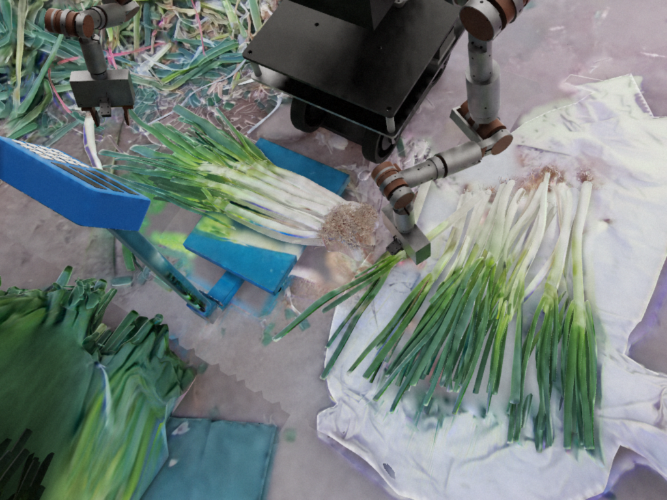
Given 0.5 metres, is the blue platform scale at (103, 204) nearer the camera than that? Write 1 for yes and 0 for no.
Answer: 0
Given 1 metre, is the point at (145, 441) nearer the camera than that? Write 1 for yes and 0 for no.
Answer: 0
Given 1 metre, is the green onion at (400, 256) nearer the camera than that? Write 1 for yes and 0 for no.
Answer: 0
Given 1.2 metres, is the point at (492, 386) nearer the camera than that? Write 1 for yes and 0 for no.
Answer: 0
Given 4 metres, is the point at (118, 67) nearer the camera than that? Write 1 for yes and 0 for no.
Answer: 1
